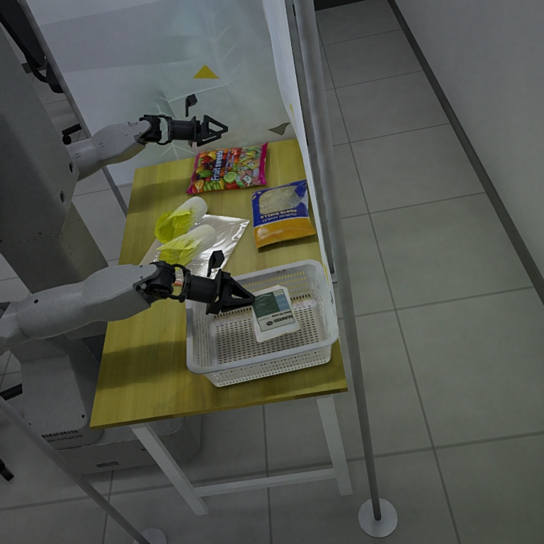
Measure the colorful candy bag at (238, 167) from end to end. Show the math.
Physical size ≈ 24.6 cm
Endpoints: (192, 174), (265, 163)
Apparent size = sqrt((265 - 192)^2 + (174 - 163)^2) = 74 px
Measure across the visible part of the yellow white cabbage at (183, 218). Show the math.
Physical size ≈ 17.8 cm
Endpoints: (155, 234), (206, 205)
Apparent size = sqrt((206 - 155)^2 + (234 - 205)^2) = 59 px
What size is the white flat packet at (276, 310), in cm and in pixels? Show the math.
Physical size ≈ 9.5 cm
Endpoints: (252, 318), (292, 306)
Apparent size = sqrt((292 - 252)^2 + (318 - 306)^2) = 42 px
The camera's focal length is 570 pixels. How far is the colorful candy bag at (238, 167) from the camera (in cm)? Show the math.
Depth = focal length * physical size / apparent size = 570 * 24.6 / 74 = 189.5 cm
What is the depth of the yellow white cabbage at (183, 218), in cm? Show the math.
Depth = focal length * physical size / apparent size = 570 * 17.8 / 59 = 172.0 cm
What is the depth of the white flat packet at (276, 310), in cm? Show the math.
Depth = focal length * physical size / apparent size = 570 * 9.5 / 42 = 128.9 cm
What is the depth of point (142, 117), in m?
1.627
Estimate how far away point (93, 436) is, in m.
1.856
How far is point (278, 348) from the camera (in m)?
1.365
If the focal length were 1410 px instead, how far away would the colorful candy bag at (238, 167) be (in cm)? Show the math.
Depth = focal length * physical size / apparent size = 1410 * 24.6 / 74 = 468.7 cm
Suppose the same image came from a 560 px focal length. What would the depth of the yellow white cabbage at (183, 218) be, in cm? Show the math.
Depth = focal length * physical size / apparent size = 560 * 17.8 / 59 = 168.9 cm
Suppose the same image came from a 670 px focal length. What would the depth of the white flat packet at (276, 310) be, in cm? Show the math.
Depth = focal length * physical size / apparent size = 670 * 9.5 / 42 = 151.5 cm
